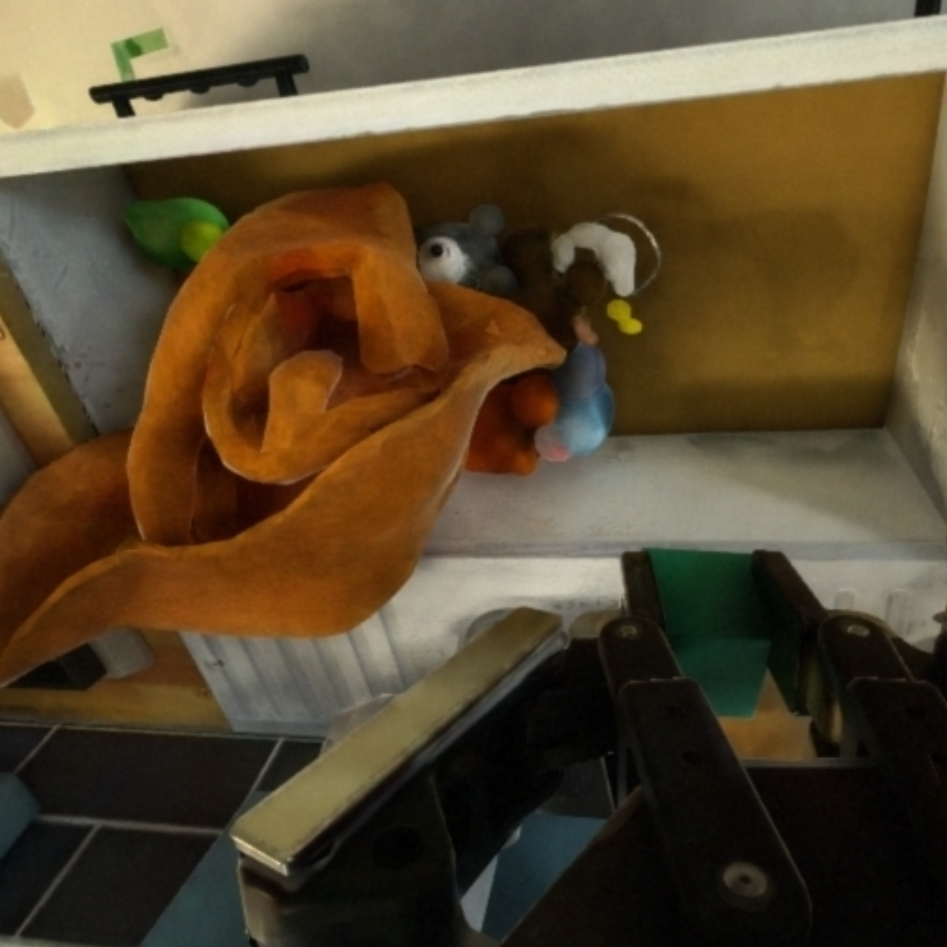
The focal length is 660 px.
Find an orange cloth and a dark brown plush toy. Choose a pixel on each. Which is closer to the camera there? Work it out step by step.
Orange cloth: at (259, 351), depth ≈ 22.1 cm
Dark brown plush toy: at (544, 269), depth ≈ 25.5 cm
Comparison: 22.1 < 25.5
Answer: orange cloth
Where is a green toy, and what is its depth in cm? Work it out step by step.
Position in the image: (173, 246)
Edge pixels: (175, 199), (181, 269)
Size in the image = √((181 - 175)² + (269 - 199)²) = 70 px
Physical size ≈ 2.7 cm
Distance from the camera = focal length × physical size / size in the image = 660 × 2.7 / 70 = 25.5 cm
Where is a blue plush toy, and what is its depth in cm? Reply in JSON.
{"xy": [586, 419], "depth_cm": 28.1}
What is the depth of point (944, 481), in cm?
24.5
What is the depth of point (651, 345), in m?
0.305
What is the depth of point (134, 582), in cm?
21.9
